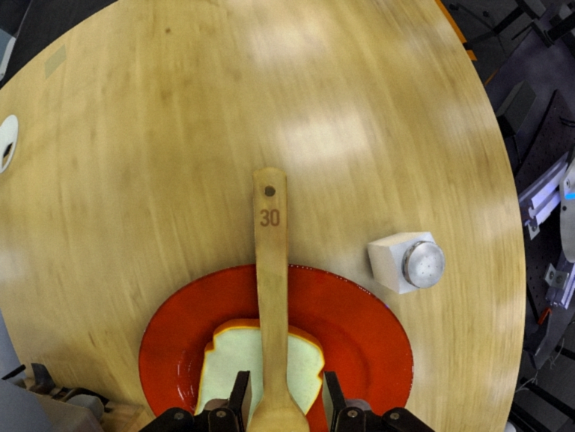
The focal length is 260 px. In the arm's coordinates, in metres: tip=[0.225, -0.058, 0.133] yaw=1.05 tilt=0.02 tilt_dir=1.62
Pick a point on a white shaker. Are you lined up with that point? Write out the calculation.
White shaker: pixel (390, 275)
Going straight down, the gripper lands at: (286, 350)
Error right in the picture ≈ 0.074 m
Error up in the picture ≈ 0.058 m
Picture right, in the arm's axes = (cos(yaw), sin(yaw)) = (cos(1.05), sin(1.05)) = (0.498, 0.867)
Picture up, in the arm's axes = (-sin(yaw), cos(yaw)) = (-0.867, 0.498)
Move = error right × picture right + error up × picture up = 0.074 × (0.498, 0.867) + 0.058 × (-0.867, 0.498) = (-0.013, 0.093) m
New position = tip + move = (0.225, -0.058) + (-0.013, 0.093) = (0.212, 0.035) m
Length of the move = √((-0.013)² + 0.093²) = 0.094 m
Lined up (within 0.02 m)? 0.094 ≥ 0.02, so no
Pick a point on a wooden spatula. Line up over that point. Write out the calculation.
Wooden spatula: pixel (270, 280)
Going straight down, the gripper lands at: (286, 350)
Error right in the picture ≈ -0.010 m
Error up in the picture ≈ 0.055 m
Picture right, in the arm's axes = (cos(yaw), sin(yaw)) = (cos(1.05), sin(1.05)) = (0.498, 0.867)
Picture up, in the arm's axes = (-sin(yaw), cos(yaw)) = (-0.867, 0.498)
Move = error right × picture right + error up × picture up = -0.010 × (0.498, 0.867) + 0.055 × (-0.867, 0.498) = (-0.053, 0.019) m
New position = tip + move = (0.225, -0.058) + (-0.053, 0.019) = (0.172, -0.039) m
Length of the move = √((-0.053)² + 0.019²) = 0.056 m
Lined up to begin with (within 0.02 m)? 0.056 ≥ 0.02, so no
